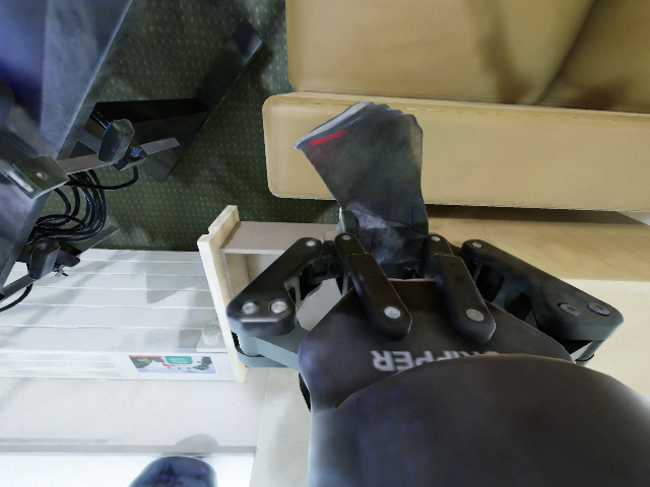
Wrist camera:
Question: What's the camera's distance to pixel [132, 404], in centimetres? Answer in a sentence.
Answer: It's about 62.0 cm away.

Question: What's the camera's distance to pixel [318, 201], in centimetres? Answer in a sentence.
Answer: It's about 104.7 cm away.

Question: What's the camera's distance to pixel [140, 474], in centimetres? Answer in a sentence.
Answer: It's about 47.3 cm away.

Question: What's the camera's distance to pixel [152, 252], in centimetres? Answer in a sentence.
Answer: It's about 95.7 cm away.

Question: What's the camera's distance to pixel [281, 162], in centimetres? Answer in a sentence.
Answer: It's about 27.8 cm away.

